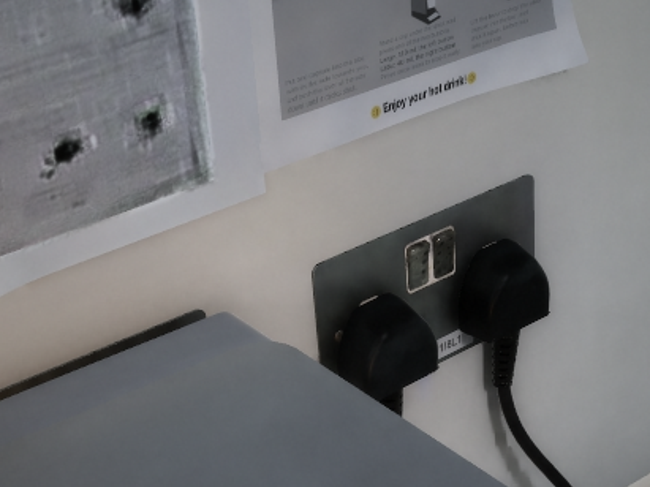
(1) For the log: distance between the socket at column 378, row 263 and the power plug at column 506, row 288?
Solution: My estimate is 74 millimeters.
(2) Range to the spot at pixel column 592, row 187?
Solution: 805 millimeters.
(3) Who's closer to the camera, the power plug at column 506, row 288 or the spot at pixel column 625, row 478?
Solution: Looks like the power plug at column 506, row 288.
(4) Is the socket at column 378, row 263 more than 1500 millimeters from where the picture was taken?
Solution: no
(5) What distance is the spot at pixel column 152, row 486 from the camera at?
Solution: Somewhere near 527 millimeters.
